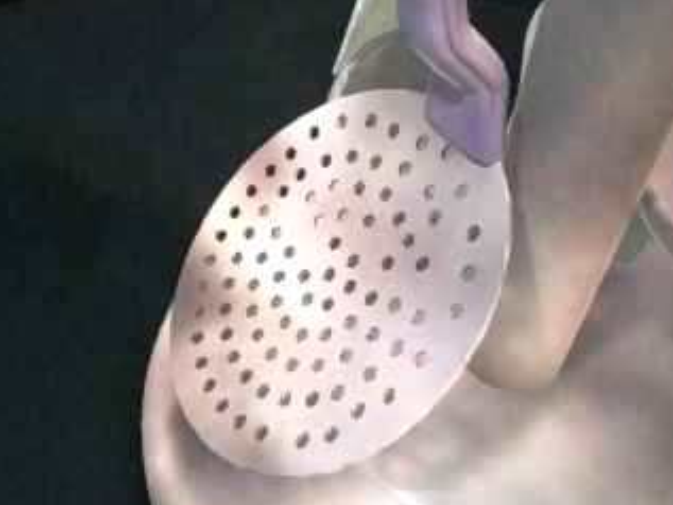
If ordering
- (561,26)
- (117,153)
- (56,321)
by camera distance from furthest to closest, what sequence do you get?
(117,153) → (56,321) → (561,26)

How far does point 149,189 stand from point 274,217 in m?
0.078

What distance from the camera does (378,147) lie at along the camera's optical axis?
0.321 feet

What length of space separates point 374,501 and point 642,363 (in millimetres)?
58

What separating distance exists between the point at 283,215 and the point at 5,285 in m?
0.080

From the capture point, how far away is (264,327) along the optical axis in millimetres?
98

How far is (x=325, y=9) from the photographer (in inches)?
10.63

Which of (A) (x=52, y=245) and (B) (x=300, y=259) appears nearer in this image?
(B) (x=300, y=259)

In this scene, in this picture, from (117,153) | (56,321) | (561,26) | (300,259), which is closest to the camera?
(561,26)

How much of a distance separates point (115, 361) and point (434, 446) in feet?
0.223

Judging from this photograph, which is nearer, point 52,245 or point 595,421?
point 595,421

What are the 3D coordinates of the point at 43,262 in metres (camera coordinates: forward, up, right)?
(0.149, -0.002, -0.073)

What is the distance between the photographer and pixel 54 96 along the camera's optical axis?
20.8cm

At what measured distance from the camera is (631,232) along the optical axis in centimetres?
13.3

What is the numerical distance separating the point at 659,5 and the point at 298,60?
18.0 cm

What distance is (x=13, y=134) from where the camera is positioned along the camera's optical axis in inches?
7.48

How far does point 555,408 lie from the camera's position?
111 millimetres

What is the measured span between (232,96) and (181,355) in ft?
0.431

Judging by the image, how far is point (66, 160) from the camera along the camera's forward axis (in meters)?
0.181

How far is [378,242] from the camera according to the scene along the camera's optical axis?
9.2 centimetres

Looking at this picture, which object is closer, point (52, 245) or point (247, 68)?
point (52, 245)

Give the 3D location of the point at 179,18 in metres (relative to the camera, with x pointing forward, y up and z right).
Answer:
(0.260, 0.100, -0.067)

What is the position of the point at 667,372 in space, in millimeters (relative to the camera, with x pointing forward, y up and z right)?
(118, -22, 61)
